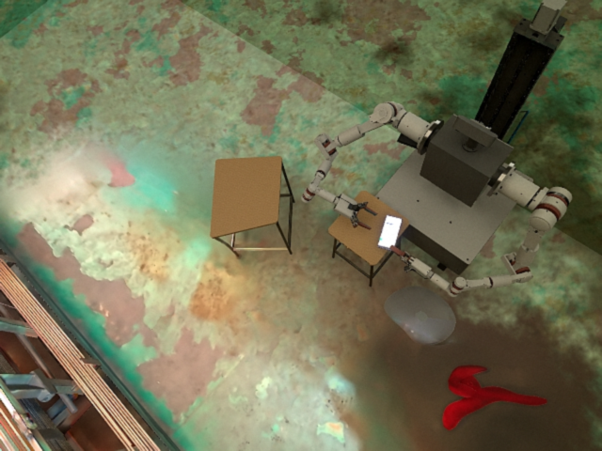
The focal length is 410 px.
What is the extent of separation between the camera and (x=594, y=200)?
7.659ft

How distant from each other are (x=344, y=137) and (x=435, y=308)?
98.8 cm

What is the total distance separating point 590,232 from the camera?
2270mm

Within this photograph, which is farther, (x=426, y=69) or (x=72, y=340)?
(x=426, y=69)

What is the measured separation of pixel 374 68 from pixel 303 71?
50.6cm

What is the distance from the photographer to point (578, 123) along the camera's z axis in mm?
2524

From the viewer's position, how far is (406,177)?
2.10 metres

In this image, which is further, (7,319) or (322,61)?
(322,61)

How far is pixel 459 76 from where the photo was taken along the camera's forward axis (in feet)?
9.06

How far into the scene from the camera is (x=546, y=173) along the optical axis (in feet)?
7.97

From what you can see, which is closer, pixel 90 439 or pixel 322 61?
pixel 90 439

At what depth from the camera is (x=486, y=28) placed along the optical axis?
2882mm

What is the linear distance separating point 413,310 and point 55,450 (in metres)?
1.69

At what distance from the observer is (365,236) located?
196.6 cm

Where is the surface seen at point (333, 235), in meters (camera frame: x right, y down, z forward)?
(0.158, 0.048, 1.988)

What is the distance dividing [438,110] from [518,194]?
1.28 m

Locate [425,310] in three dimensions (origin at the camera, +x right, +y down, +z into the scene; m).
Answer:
(0.642, 0.438, 2.108)
